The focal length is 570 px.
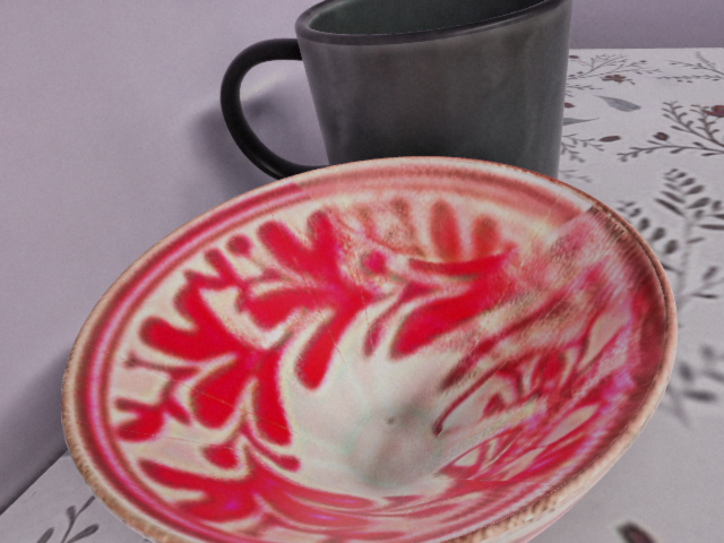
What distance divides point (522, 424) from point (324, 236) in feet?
0.246

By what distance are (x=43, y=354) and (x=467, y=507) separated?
0.534 ft

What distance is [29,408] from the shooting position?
0.631ft

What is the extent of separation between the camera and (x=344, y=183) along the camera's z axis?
0.530 ft

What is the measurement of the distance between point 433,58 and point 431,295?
0.065 meters

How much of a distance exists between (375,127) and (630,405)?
11.5cm

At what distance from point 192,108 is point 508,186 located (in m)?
0.145

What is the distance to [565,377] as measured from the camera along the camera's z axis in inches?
4.38

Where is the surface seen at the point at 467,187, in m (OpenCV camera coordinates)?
(0.028, -0.023, 0.152)

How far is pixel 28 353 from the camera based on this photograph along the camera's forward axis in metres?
0.189

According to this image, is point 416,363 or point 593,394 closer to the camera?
point 593,394

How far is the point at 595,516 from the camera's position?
129 mm

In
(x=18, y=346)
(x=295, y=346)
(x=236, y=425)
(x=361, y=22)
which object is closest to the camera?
(x=236, y=425)

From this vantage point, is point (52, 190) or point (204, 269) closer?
point (204, 269)

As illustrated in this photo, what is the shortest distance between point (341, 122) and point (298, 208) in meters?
0.038

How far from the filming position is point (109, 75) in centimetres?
19.9

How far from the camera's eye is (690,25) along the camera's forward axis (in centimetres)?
40.9

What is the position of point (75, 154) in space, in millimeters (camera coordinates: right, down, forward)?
(-95, -39, 192)

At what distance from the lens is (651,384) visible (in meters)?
0.085

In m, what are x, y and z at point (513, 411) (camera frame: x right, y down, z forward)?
(0.032, 0.030, 0.121)

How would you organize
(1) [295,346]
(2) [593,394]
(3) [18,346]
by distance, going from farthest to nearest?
(3) [18,346] > (1) [295,346] > (2) [593,394]

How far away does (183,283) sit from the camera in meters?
0.141
